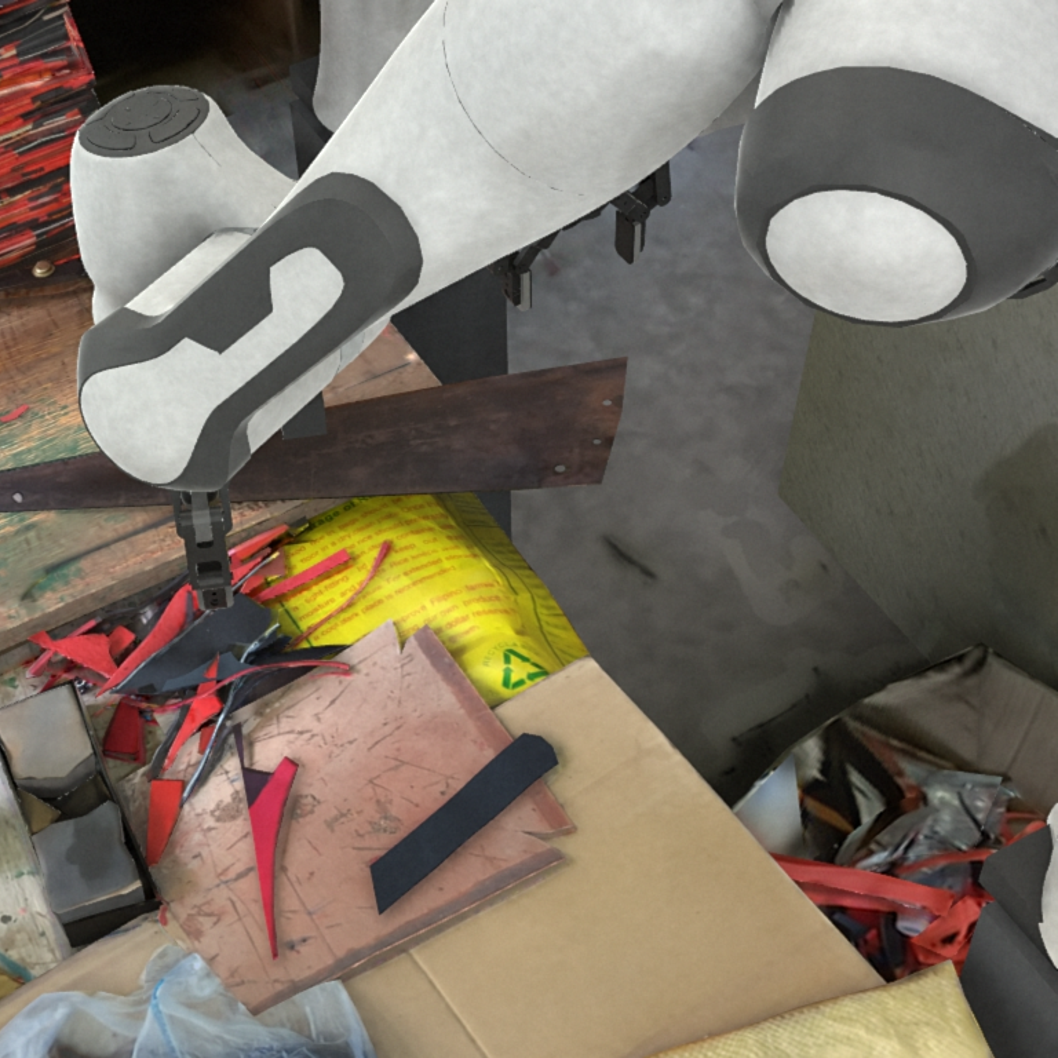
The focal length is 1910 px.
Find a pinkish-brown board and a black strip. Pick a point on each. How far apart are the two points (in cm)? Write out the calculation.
Pinkish-brown board: pixel (390, 743), depth ≈ 126.8 cm
Black strip: pixel (401, 871), depth ≈ 120.0 cm
Gap in the image plane ≈ 7.3 cm
Depth gap = 126.8 − 120.0 = 6.8 cm
Straight-line distance = √(gap in the image plane² + depth gap²) = √(7.3² + 6.8²) = 10.0 cm
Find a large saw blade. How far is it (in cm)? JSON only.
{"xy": [489, 452], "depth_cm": 139.5}
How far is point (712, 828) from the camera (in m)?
1.205
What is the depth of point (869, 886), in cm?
197.3
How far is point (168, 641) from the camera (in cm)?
135.0
